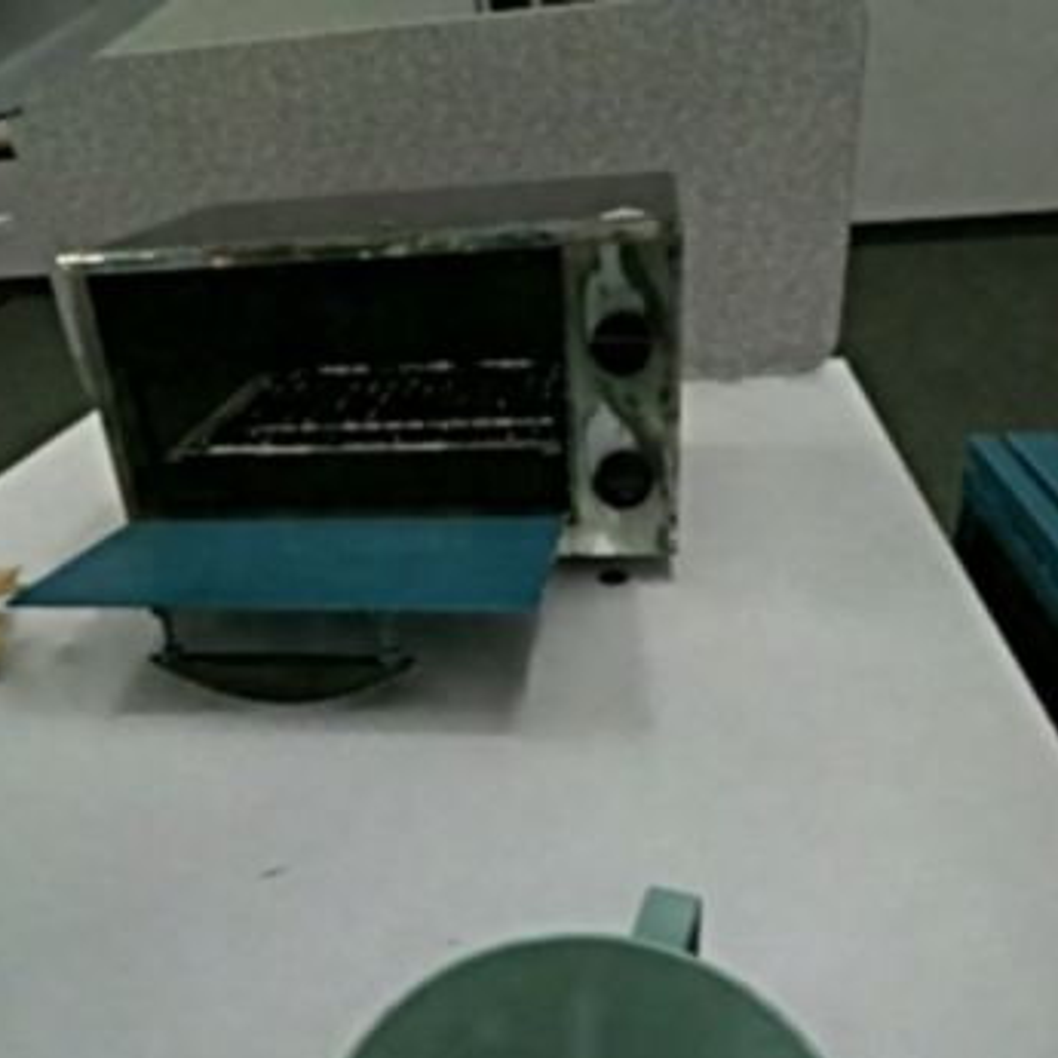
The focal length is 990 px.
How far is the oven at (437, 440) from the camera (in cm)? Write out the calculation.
Physical size ≈ 36.5 cm
Edges: (113, 464), (680, 423)
Apparent size = √((680 - 113)² + (464 - 423)²) = 568 px
Depth = focal length × physical size / apparent size = 990 × 36.5 / 568 = 63.6 cm
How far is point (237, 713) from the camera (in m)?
0.527
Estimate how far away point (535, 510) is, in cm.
60.6
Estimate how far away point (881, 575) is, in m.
0.596
